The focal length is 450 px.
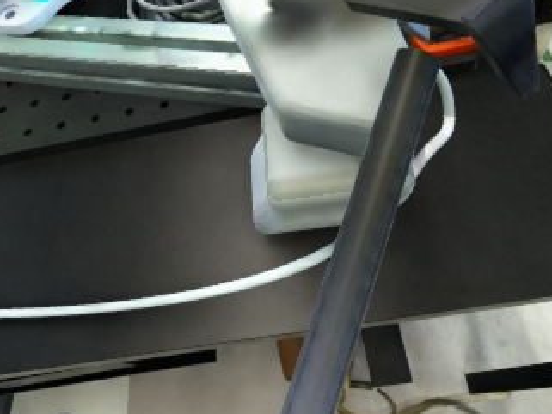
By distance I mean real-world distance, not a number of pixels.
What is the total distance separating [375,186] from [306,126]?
0.174 ft

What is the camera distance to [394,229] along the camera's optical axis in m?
0.26

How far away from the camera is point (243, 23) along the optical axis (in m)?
0.14

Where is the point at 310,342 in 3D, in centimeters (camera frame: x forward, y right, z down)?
(9.0, 0.6, 2.2)

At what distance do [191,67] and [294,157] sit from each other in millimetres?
148

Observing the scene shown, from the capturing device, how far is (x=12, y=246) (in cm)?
29.9

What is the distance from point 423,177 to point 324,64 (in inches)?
6.26

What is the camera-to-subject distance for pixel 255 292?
0.27m

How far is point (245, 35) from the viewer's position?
0.465 feet

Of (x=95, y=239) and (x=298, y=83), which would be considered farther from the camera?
(x=95, y=239)

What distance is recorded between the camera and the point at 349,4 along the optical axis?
8.9cm

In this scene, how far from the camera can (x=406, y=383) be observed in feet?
2.95

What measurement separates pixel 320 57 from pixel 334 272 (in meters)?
0.07

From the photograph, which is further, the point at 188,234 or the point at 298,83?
the point at 188,234

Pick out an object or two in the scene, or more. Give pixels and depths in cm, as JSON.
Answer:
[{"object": "white cable", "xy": [241, 284], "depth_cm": 21.5}]

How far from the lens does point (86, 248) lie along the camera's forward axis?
0.29 metres

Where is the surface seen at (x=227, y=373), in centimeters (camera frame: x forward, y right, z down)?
(95.1, -9.1, 29.0)
